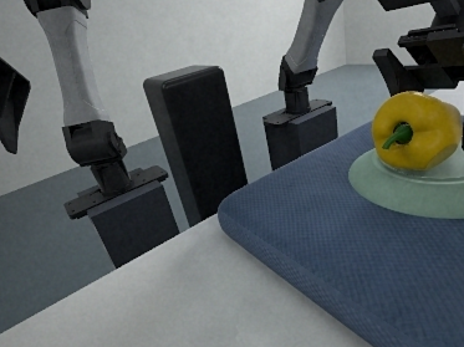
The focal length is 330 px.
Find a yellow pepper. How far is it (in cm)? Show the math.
Location: (403, 126)
Endpoints: (417, 92), (417, 170)
Span in pixels = 170 - 92 = 78 px
True span ~ 8.1 cm
Depth = focal length * true span / span in pixels = 330 * 8.1 / 78 = 34.3 cm
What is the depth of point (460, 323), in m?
0.23
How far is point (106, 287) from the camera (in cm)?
41.1
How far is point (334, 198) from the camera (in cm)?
39.8
